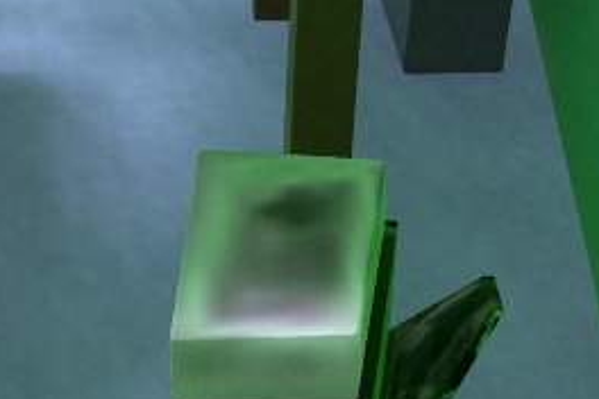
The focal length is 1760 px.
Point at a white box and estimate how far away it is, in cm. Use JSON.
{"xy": [282, 323], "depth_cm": 82.2}
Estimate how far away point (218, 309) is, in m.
0.833
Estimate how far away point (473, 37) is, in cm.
211.6
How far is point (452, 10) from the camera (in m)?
2.090
